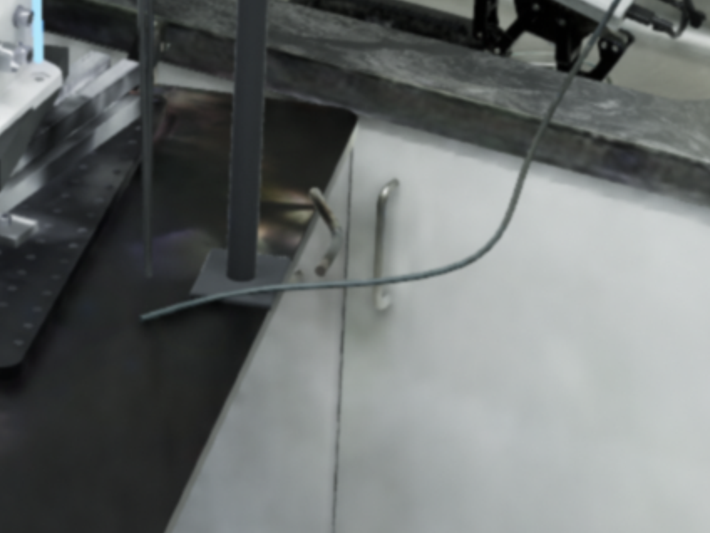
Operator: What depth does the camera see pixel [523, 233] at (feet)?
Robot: 12.2 ft
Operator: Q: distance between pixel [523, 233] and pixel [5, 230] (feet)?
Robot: 1.5 ft
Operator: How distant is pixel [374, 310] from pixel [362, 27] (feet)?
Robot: 0.7 ft
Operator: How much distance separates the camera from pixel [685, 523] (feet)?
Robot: 12.3 ft
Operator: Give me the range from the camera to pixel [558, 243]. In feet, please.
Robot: 12.1 ft
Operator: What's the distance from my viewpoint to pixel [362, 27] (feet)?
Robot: 12.4 ft
